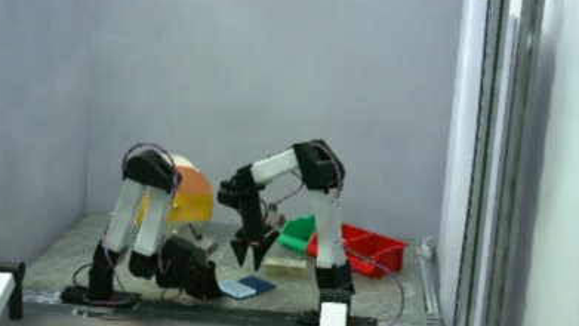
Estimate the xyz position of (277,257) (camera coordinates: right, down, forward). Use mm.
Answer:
(-36, 286, 2771)

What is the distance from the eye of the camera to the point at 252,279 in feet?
8.364

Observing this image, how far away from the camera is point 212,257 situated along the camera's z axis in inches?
107.65

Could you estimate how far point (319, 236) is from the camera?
89.08 inches

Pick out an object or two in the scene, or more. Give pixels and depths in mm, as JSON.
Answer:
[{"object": "dark blue card holder", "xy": [240, 288], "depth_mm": 2455}]

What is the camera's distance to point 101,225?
2.963 metres

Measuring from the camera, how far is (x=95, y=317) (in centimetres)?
223.7

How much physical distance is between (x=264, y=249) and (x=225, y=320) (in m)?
0.279

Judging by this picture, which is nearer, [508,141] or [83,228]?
[508,141]

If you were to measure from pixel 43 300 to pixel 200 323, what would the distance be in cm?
42.4

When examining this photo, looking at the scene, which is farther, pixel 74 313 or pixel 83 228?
pixel 83 228

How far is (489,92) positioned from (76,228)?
157.4 centimetres

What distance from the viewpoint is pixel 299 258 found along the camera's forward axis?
2.770 meters

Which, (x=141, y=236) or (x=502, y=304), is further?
(x=141, y=236)

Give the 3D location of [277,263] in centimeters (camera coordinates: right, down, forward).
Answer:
(-3.4, 28.6, 261.5)

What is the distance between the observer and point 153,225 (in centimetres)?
224.9

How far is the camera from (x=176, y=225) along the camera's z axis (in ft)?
8.994

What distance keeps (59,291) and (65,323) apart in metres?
0.226
